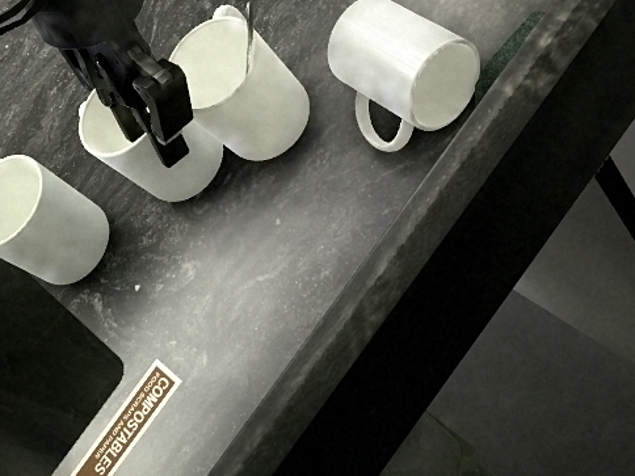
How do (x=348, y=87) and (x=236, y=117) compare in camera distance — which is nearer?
(x=236, y=117)

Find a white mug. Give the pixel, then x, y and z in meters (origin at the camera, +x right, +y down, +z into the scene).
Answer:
[408, 45], at (0.061, -0.129, 0.756)

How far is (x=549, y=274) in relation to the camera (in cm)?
124.5

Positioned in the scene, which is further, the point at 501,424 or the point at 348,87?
the point at 501,424

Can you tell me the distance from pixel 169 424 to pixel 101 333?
0.350 feet

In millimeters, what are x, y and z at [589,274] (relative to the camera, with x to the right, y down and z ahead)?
(260, 35, 1082)

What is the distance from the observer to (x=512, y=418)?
1.498 meters

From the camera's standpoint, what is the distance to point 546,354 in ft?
4.956

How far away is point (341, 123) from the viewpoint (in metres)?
0.846

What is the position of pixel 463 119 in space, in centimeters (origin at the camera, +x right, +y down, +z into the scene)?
(10.3, -8.3, 79.5)

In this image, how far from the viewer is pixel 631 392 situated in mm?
1437

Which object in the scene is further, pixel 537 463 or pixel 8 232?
pixel 537 463

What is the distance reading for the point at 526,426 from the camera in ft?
4.871

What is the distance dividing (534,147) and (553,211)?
0.214 feet

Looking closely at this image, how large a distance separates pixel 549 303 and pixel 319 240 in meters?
0.715

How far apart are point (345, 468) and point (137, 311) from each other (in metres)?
0.252

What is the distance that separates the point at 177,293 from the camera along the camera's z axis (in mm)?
855

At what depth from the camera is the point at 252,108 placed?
2.632ft
